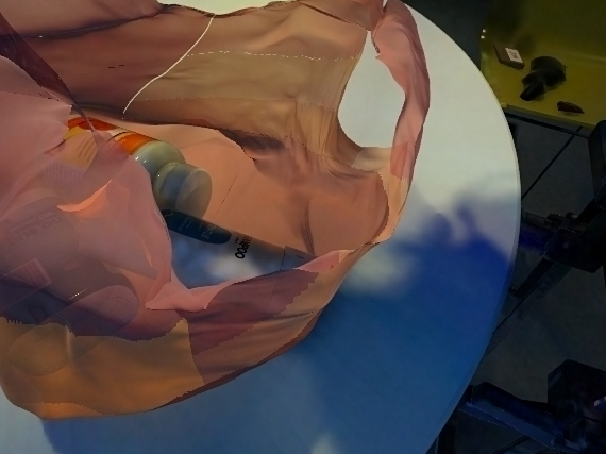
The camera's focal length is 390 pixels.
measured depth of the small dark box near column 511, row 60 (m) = 1.14
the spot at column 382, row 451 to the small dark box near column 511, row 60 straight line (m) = 1.27
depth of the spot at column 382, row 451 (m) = 0.18
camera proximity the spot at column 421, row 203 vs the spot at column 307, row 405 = spot at column 307, row 405
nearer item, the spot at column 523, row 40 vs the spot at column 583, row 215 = spot at column 583, row 215
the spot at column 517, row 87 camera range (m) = 1.08
